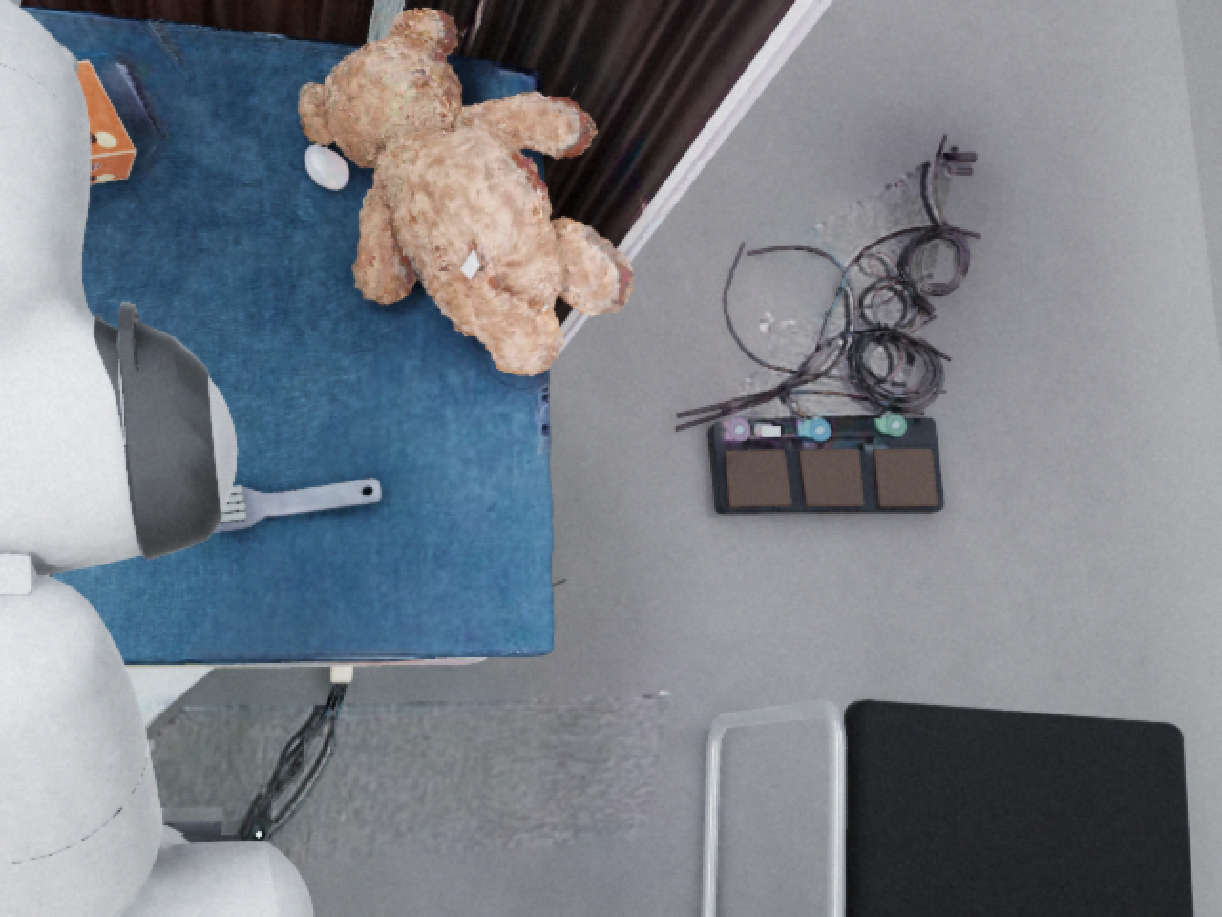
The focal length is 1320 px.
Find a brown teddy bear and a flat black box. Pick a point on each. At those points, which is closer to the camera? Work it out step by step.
Brown teddy bear: pixel (497, 216), depth ≈ 116.9 cm
Flat black box: pixel (758, 467), depth ≈ 208.1 cm
Compare the depths: 116.9 < 208.1
Answer: brown teddy bear
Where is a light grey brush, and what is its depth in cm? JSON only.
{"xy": [247, 503], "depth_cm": 116.9}
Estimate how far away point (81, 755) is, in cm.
58.7
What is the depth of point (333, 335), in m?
1.240
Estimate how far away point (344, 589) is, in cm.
118.9
